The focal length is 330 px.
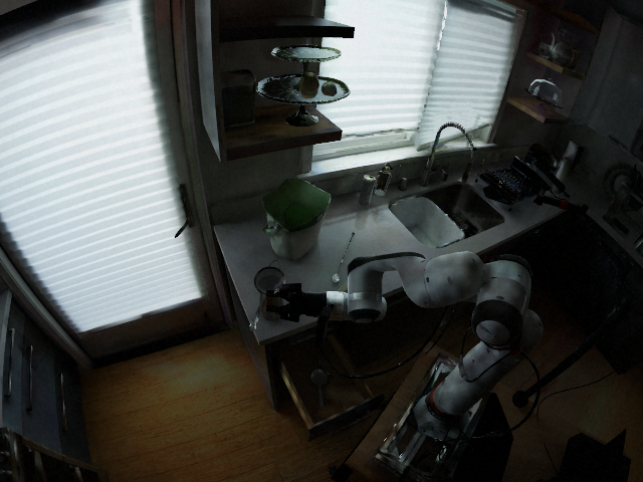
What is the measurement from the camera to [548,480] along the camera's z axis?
403mm

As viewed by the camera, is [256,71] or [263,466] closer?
[256,71]

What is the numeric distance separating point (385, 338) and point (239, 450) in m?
1.015

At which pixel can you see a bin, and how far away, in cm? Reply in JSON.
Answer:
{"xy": [290, 238], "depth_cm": 119.6}

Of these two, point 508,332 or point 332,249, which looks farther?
point 332,249

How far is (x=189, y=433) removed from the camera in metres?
1.524

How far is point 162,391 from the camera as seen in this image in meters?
1.680

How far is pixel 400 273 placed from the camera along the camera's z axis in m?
0.745

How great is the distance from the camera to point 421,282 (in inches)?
26.21

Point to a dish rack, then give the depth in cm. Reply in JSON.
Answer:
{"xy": [500, 189], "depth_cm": 182.6}

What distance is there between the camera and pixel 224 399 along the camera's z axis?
170.8cm

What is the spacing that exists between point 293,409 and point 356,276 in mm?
1230

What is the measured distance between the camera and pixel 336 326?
1277 mm

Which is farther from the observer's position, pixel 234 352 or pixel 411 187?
pixel 234 352

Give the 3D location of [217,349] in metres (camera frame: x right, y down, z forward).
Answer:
(-0.662, 0.694, 1.937)

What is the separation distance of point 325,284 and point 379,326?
0.427 meters

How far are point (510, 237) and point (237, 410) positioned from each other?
1.803m

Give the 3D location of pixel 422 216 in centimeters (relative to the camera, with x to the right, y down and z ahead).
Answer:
(58.4, -14.2, 183.3)

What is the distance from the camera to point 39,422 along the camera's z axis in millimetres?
917
